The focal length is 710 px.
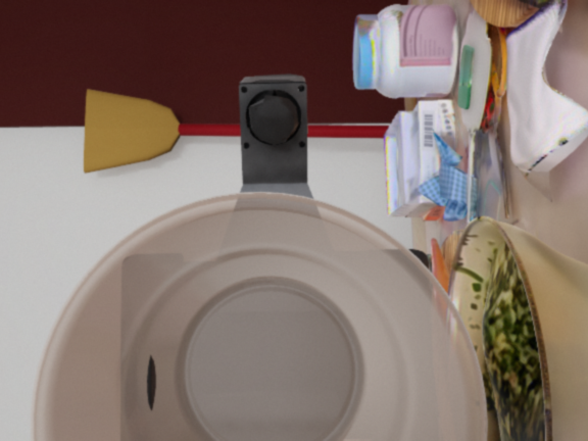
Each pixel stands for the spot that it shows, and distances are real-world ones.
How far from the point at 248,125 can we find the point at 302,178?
2.9 cm

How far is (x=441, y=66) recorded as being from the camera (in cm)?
87.7

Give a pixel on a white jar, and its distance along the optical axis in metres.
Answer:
[420,62], 0.874 metres

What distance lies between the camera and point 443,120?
0.894 metres

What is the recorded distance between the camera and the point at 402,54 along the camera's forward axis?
34.21 inches

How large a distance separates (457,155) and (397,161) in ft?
0.560

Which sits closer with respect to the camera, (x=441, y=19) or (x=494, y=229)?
(x=494, y=229)

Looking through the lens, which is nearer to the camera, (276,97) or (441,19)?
(276,97)

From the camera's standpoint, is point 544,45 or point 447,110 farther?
point 447,110

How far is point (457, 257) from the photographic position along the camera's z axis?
52.0 cm

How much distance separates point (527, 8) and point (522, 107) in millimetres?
114

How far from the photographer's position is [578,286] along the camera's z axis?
0.397 m

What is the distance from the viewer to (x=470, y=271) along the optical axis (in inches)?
20.72

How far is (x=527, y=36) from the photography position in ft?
1.683

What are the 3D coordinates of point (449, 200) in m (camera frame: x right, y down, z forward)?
(0.182, -0.023, 0.832)

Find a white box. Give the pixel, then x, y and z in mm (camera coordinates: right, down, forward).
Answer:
[400,165], at (144, -74, 958)

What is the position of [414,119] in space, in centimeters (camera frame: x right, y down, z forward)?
(15.3, -12.7, 89.8)

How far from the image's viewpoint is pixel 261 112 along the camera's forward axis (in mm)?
252

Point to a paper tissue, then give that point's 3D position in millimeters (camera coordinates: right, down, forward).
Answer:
(552,126), at (177, -65, 487)

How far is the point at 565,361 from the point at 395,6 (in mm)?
633
